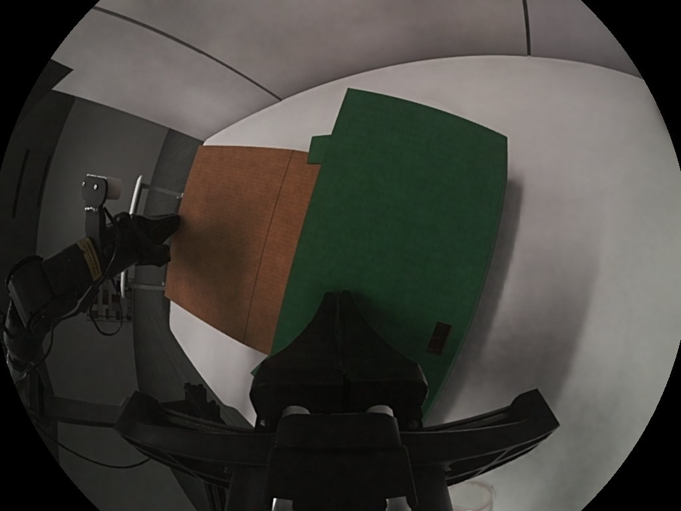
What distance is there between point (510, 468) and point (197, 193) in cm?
48.9

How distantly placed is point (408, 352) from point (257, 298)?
0.214m

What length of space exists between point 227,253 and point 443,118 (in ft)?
0.913

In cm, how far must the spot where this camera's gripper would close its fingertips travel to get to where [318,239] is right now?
3.7

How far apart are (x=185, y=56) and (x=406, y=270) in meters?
0.443

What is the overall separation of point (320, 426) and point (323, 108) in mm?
365

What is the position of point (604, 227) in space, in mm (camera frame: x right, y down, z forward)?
(212, -22, 109)

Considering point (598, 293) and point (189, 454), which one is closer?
point (189, 454)

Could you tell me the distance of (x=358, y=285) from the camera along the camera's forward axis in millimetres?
126

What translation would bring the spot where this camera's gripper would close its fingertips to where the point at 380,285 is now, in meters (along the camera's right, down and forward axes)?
(0.023, -0.011, -0.001)

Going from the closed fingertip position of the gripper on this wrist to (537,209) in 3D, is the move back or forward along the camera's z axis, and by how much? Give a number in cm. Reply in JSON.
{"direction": "forward", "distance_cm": 2.3}

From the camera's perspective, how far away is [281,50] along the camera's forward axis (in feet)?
0.795

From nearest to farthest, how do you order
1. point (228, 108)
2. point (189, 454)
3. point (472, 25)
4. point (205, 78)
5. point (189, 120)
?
point (189, 454) < point (472, 25) < point (205, 78) < point (228, 108) < point (189, 120)

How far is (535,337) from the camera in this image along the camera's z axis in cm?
13.9

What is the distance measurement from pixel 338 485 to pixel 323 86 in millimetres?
418

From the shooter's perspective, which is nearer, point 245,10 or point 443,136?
point 443,136

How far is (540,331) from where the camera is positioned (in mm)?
137

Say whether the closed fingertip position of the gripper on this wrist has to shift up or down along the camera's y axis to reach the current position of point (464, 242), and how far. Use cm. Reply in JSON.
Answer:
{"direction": "up", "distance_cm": 3.4}

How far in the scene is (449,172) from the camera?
0.118 meters

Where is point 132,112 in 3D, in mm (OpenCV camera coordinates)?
(-562, -387, 397)

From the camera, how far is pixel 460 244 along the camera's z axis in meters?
0.119

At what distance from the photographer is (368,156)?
124mm

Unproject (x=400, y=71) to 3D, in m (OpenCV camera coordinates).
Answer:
(0.076, -0.232, 0.237)

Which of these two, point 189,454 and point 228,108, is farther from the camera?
point 228,108

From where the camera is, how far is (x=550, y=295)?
136mm

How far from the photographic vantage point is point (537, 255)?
0.146 m

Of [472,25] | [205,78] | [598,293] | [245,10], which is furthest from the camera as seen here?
[205,78]
